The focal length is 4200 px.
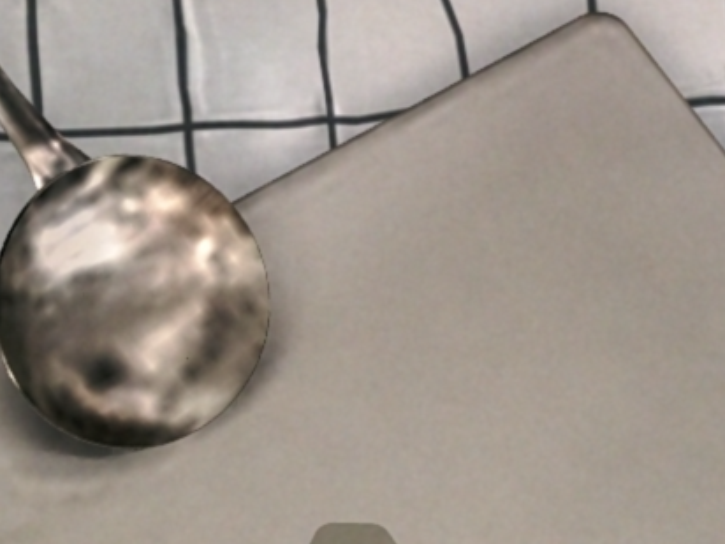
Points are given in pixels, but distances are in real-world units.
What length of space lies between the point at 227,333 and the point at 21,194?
0.077 meters

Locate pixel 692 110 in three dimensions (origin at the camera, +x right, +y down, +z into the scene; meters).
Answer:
(0.088, -0.043, 1.118)

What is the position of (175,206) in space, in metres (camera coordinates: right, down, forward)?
(-0.047, -0.016, 1.066)

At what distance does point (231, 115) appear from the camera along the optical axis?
1.126 meters

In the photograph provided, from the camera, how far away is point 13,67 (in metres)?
1.131

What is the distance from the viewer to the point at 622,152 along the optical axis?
1.111 metres

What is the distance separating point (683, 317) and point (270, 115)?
0.127 m

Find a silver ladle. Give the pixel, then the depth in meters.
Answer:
[120, 243], 1.066 meters

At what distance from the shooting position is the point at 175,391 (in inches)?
42.07

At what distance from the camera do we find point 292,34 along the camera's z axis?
1.140 m

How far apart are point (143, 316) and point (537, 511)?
11.2cm

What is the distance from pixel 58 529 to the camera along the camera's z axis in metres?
1.051

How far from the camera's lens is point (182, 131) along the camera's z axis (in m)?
1.123

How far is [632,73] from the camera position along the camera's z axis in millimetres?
1123
